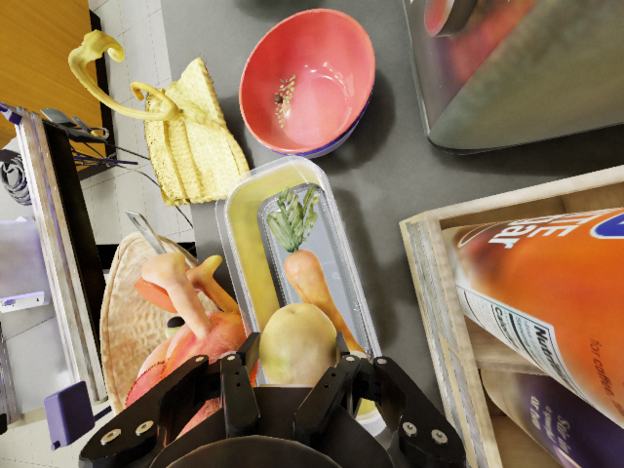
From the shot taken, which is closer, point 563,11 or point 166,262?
point 563,11

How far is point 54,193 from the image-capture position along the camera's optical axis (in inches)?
13.94

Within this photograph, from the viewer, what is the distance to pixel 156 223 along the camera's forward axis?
142.2 cm

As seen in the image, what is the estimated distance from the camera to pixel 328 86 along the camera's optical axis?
8.56 inches

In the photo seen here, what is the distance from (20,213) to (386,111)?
2.406 feet

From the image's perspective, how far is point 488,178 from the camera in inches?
7.23

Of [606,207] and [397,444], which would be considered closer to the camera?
[397,444]

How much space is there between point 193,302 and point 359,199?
0.191m

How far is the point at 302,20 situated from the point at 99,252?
2.153 ft

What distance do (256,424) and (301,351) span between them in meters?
0.062

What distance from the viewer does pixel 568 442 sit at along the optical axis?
4.09 inches

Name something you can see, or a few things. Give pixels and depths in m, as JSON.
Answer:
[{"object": "red bowl", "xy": [309, 35], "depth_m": 0.196}, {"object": "yellow cloth", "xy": [194, 137], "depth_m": 0.253}, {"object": "orange carrot", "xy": [307, 265], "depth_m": 0.186}]

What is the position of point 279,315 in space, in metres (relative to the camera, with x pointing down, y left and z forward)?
(0.068, 0.027, 0.153)

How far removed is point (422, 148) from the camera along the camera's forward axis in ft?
0.653

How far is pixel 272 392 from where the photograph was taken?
9.2 cm

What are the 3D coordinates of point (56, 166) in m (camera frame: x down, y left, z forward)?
(-0.138, 0.520, 0.372)

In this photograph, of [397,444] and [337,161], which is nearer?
[397,444]

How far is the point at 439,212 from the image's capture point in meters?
0.119
